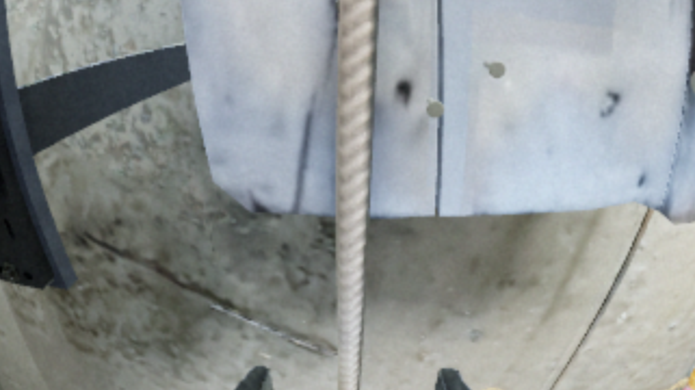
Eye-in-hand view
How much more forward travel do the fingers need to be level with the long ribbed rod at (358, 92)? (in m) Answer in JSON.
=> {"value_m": 0.069}
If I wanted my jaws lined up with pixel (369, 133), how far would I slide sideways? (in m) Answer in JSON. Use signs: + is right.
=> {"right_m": 0.004}
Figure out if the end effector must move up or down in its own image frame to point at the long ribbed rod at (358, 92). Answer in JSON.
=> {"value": "up"}
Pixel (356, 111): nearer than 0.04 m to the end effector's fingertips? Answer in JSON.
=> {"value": false}
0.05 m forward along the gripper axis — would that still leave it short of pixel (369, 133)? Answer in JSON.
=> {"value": true}
